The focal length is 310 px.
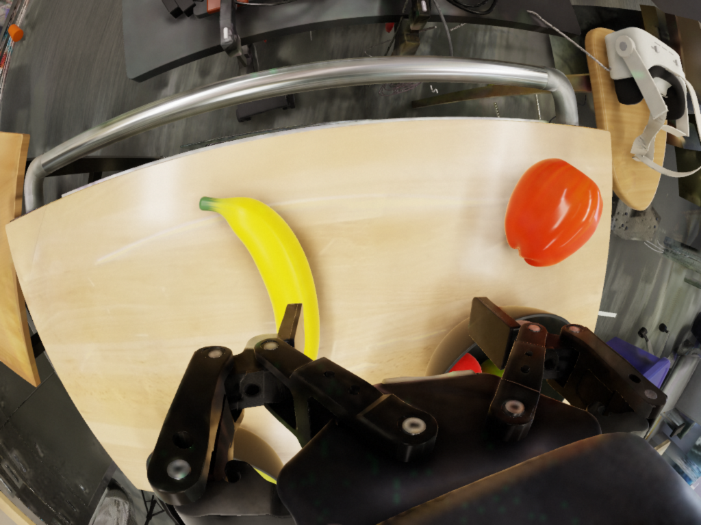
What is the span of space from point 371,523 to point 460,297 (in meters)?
0.248

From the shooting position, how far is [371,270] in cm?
25.4

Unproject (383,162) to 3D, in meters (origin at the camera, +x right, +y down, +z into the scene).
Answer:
(0.025, -0.077, 0.229)

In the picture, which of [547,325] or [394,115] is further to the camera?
[394,115]

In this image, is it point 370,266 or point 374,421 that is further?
point 370,266

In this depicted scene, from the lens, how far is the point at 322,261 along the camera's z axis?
0.814ft

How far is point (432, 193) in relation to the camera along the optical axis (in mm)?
240

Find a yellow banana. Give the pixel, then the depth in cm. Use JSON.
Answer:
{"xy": [256, 221], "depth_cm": 20.4}

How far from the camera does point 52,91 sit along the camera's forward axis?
798mm

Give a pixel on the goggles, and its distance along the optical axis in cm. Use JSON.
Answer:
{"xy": [639, 63], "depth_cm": 21.2}

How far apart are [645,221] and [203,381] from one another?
2026 mm

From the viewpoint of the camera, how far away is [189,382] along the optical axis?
0.074 meters

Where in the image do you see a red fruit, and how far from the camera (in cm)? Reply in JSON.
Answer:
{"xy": [573, 204], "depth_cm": 17.5}

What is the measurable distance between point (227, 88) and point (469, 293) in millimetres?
281

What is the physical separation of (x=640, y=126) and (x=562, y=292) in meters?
0.353

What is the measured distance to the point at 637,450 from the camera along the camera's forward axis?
23 millimetres

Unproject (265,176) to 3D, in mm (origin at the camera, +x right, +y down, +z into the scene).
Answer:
(-65, -66, 225)

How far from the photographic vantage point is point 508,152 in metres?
0.234

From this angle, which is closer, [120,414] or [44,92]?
[120,414]

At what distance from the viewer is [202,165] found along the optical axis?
8.53 inches
